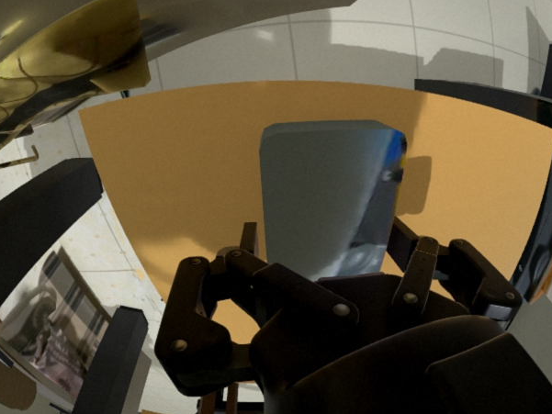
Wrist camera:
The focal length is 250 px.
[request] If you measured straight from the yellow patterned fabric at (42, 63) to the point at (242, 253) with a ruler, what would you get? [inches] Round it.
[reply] 7 in
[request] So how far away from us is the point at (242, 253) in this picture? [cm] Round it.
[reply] 11 cm
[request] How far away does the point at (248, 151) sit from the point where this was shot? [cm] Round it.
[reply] 14 cm
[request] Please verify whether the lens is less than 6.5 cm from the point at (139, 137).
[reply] no
